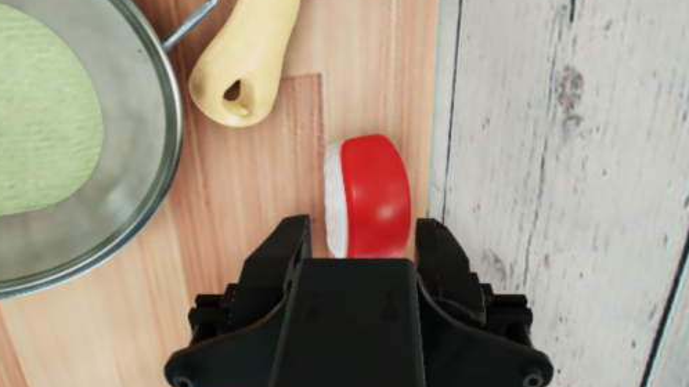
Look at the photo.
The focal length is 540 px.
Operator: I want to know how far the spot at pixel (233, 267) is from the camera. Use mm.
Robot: 219
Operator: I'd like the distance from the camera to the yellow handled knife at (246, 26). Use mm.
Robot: 167
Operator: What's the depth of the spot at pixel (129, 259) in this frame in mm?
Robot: 200
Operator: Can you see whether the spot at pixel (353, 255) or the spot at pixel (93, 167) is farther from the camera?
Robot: spot at pixel (353, 255)
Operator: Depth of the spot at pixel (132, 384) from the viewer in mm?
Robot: 223
